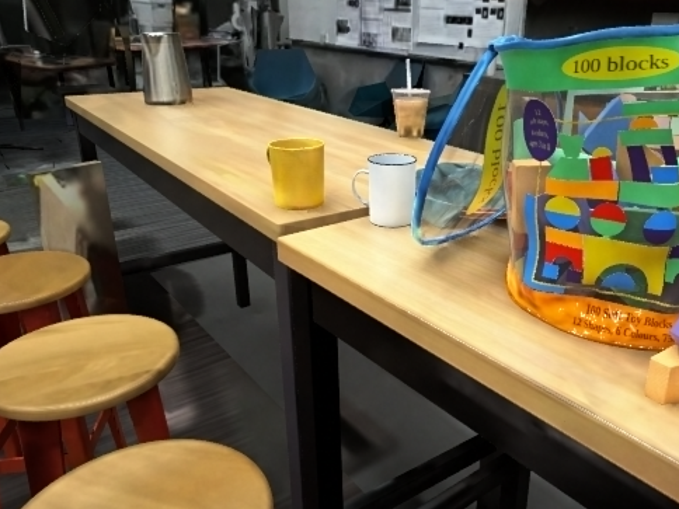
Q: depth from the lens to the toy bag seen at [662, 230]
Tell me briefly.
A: Looks like 52 centimetres.
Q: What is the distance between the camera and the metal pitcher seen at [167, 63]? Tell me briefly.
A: It's about 203 centimetres away.
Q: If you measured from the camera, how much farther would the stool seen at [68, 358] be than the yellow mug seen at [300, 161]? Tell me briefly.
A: The stool seen at [68, 358] sits 24 centimetres further back.
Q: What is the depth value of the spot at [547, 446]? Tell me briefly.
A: It's roughly 55 centimetres from the lens.
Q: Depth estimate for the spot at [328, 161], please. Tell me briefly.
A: 132 centimetres from the camera.
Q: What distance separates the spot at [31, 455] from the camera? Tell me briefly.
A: 112 centimetres from the camera.
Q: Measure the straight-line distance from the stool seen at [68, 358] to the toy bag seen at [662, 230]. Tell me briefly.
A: Just about 107 centimetres.
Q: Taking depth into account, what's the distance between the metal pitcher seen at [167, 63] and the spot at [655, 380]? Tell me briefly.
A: Close to 189 centimetres.
